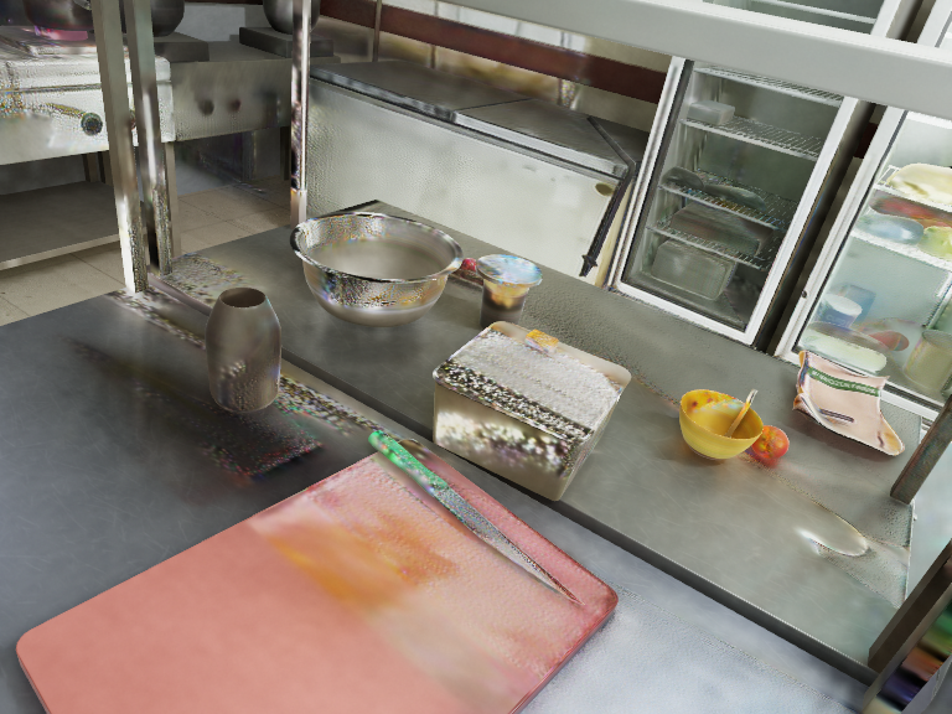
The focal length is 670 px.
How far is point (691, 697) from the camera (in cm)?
63.1
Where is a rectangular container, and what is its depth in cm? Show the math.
Pixel: (517, 372)
Edges: (464, 345), (608, 410)
Size in pixels = sqrt((608 - 464)^2 + (410 - 345)^2) = 158 px
Physical size ≈ 20.2 cm
Depth = focal length * physical size / size in pixels = 670 * 20.2 / 158 = 85.7 cm
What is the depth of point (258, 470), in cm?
79.4
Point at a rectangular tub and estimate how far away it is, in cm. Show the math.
Pixel: (502, 444)
Edges: (432, 435), (592, 449)
Size in pixels = sqrt((592 - 432)^2 + (449 - 435)^2) = 161 px
Physical size ≈ 19.9 cm
Depth = focal length * physical size / size in pixels = 670 * 19.9 / 161 = 82.8 cm
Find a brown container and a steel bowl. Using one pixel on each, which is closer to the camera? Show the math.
Brown container: pixel (228, 342), depth ≈ 81.4 cm
Steel bowl: pixel (374, 272), depth ≈ 123.2 cm
Depths: 81.4 < 123.2
Closer: brown container
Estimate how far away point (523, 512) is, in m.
0.804
